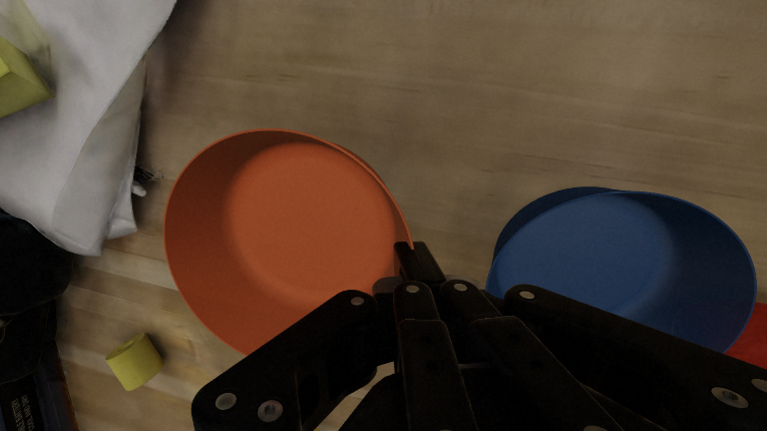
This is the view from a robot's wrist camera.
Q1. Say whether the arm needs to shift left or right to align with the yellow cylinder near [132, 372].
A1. left

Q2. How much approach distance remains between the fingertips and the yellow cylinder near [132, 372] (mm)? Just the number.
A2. 122

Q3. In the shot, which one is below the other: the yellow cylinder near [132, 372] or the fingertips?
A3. the yellow cylinder near [132, 372]

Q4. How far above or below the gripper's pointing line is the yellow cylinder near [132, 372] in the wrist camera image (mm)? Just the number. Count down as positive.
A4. 174

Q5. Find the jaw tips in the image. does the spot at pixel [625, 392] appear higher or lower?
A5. lower

